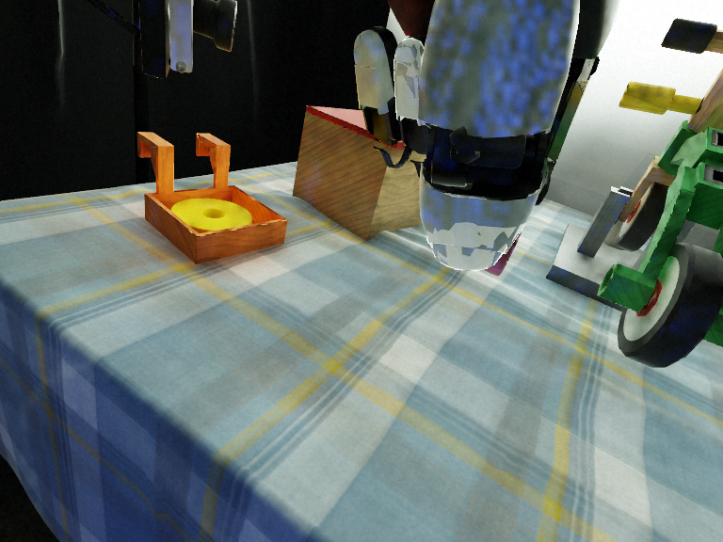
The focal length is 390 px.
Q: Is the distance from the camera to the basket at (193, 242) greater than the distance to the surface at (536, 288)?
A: no
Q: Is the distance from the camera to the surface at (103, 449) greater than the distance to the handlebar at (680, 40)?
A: no
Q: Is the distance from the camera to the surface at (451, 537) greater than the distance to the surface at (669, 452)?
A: no
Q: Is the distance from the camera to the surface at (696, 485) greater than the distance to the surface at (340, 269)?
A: no
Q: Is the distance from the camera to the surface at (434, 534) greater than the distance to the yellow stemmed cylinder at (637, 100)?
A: no
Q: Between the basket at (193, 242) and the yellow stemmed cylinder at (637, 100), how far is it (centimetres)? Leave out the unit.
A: 28.4
